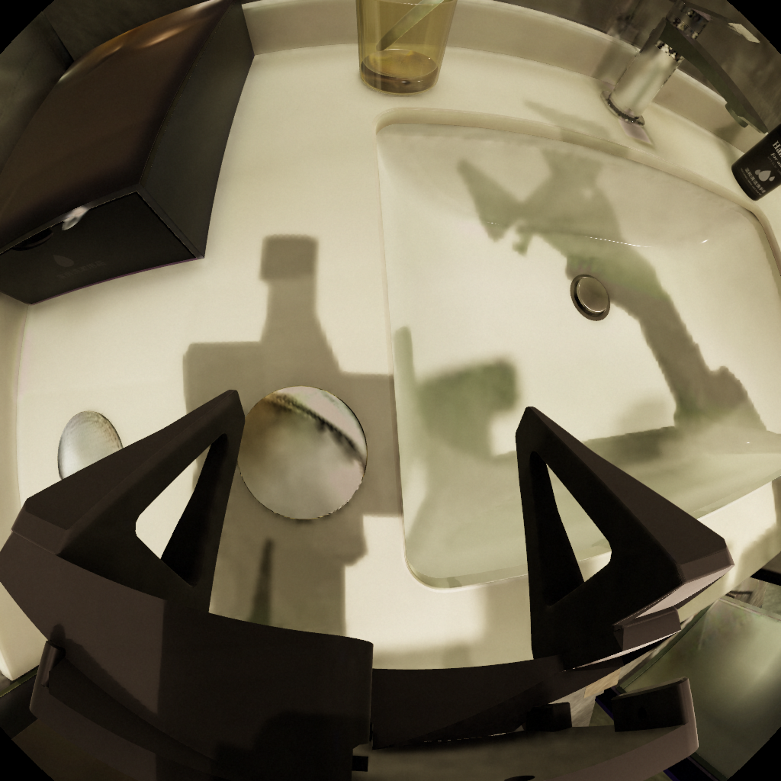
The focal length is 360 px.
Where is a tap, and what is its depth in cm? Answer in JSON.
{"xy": [632, 92], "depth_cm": 20.0}
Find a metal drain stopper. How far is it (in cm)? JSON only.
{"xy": [591, 288], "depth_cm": 37.8}
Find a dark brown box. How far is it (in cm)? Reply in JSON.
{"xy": [146, 149], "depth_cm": 11.3}
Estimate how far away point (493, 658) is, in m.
0.166
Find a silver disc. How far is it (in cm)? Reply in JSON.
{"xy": [317, 464], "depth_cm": 17.5}
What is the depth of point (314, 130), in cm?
20.6
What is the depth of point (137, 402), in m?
0.176
